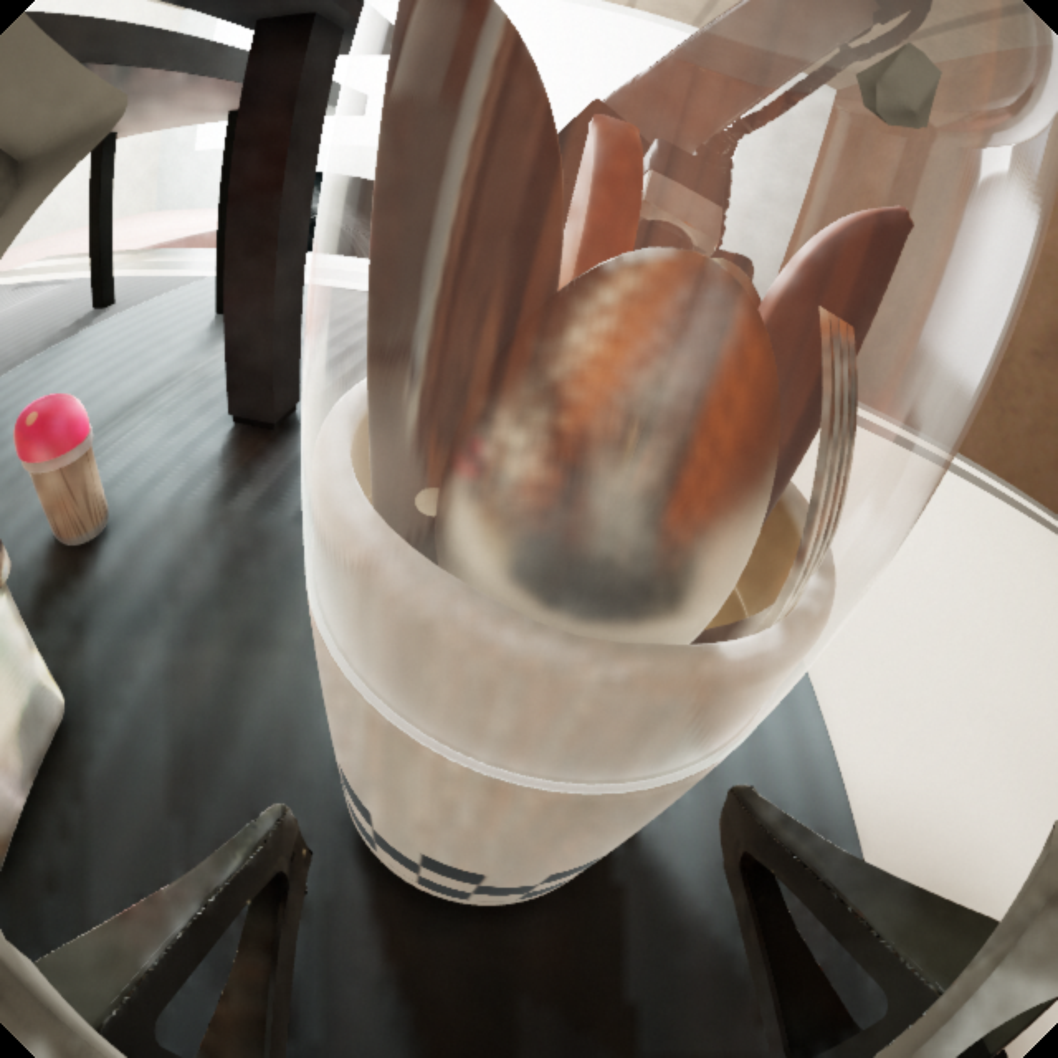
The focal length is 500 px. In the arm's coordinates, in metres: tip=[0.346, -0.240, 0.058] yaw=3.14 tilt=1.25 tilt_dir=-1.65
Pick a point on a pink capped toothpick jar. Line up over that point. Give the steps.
Pink capped toothpick jar: pixel (61, 491)
Going straight down, the gripper lands at: (463, 896)
Error right in the image ~ -0.236 m
Error up in the image ~ 0.144 m
Image right, in the arm's axes = (cos(yaw), sin(yaw)) = (cos(3.14), sin(3.14)) = (-1.000, 0.002)
Image up, in the arm's axes = (-sin(yaw), cos(yaw)) = (-0.002, -1.000)
Move = error right * image right + error up * image up = -0.236 * (-1.000, 0.002) + 0.144 * (-0.002, -1.000) = (0.236, -0.144) m
New position = tip + move = (0.346, -0.240) + (0.236, -0.144) = (0.582, -0.384) m
Length of the move = sqrt(0.236**2 + (-0.144)**2) = 0.276 m
Lined up to begin with (within 0.02 m)? 0.276 >= 0.02, so no
